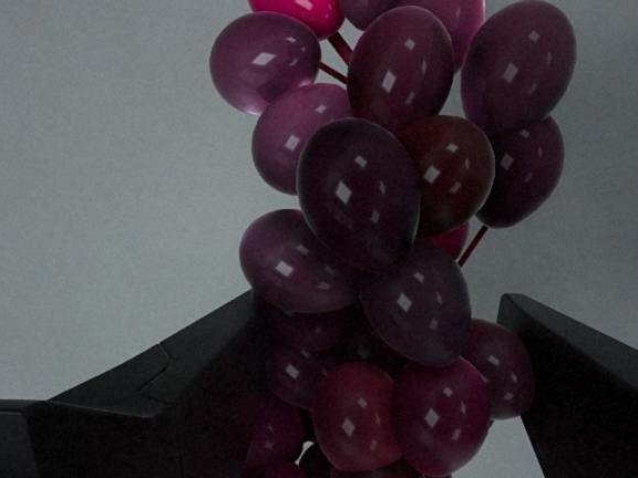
| the spot at (49, 185) depth from viewpoint | 247 millimeters. |
| depth reading for the dark purple grapes near (367, 396) | 86 millimeters. |
| 3D distance between the dark purple grapes near (367, 396) and the spot at (448, 385) | 15 millimeters. |
